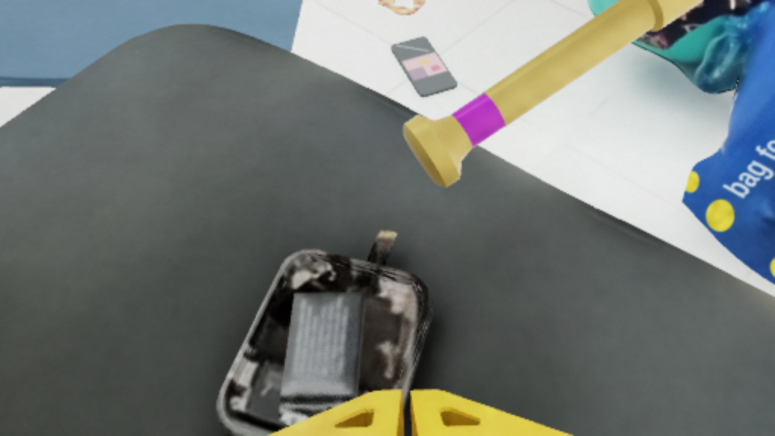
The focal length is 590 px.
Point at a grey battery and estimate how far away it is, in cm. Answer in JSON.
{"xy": [315, 355], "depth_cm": 12.0}
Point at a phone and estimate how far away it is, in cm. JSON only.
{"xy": [429, 70], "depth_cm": 107.2}
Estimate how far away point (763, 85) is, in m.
0.82
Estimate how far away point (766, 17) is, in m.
0.87
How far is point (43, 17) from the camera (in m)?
1.20
